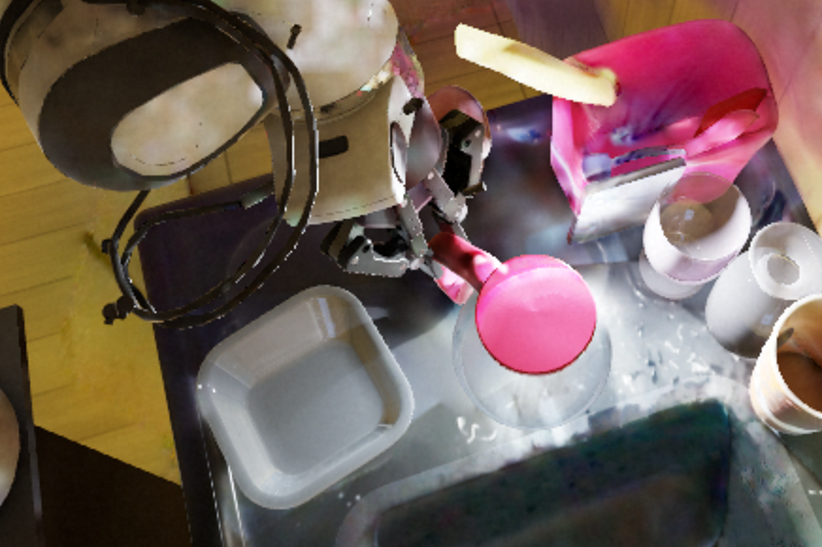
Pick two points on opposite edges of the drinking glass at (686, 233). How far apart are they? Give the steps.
Real span: about 6.6 cm
Edges: (650, 209), (731, 263)
Span in the image = sqrt((731 - 650)^2 + (263 - 209)^2) = 97 px
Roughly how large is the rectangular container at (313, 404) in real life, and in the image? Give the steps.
Real span: about 12.8 cm
Edges: (220, 448), (386, 345)
Span in the image = sqrt((386 - 220)^2 + (448 - 345)^2) = 195 px
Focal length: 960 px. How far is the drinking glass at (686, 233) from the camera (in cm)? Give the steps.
Distance from the camera = focal length * real span / span in the image = 960 * 6.6 / 97 = 65.3 cm
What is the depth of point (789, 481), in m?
0.700
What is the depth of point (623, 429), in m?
0.720
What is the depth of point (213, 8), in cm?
40.1
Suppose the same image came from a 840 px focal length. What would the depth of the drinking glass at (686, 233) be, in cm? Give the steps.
Distance from the camera = focal length * real span / span in the image = 840 * 6.6 / 97 = 57.2 cm
